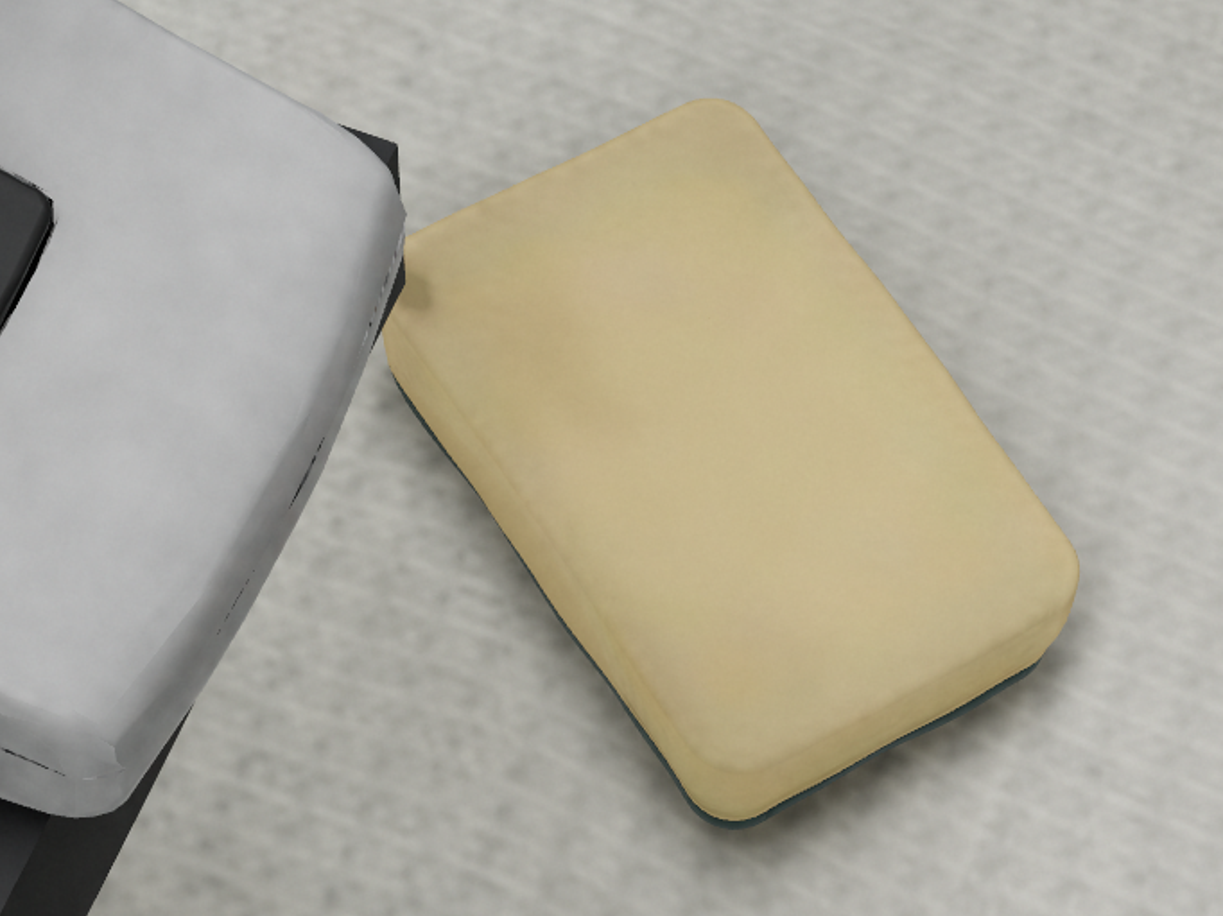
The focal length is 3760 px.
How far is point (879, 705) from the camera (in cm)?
59.2
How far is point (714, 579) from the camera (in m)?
0.602
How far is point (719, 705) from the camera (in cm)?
59.0
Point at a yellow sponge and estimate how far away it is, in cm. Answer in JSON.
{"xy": [809, 604], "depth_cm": 60.0}
